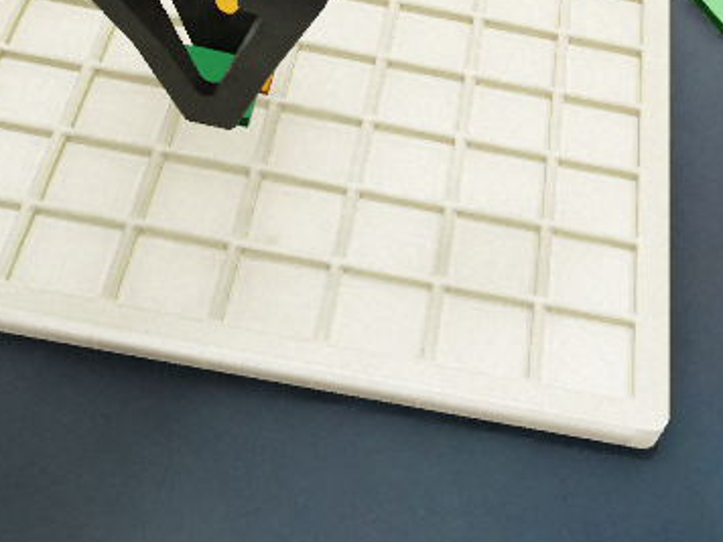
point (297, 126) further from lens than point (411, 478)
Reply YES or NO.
YES.
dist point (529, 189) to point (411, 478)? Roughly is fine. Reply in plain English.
4 inches or so.
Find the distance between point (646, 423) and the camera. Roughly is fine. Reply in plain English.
Close to 12 inches.
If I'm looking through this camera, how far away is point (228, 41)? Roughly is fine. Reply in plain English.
About 14 inches.
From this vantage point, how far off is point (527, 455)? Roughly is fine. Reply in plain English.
12 inches.
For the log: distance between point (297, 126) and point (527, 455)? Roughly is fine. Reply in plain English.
Roughly 5 inches in a straight line.
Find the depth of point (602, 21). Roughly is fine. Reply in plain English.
I'd say 16 inches.
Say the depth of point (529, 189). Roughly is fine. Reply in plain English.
Somewhere near 14 inches.
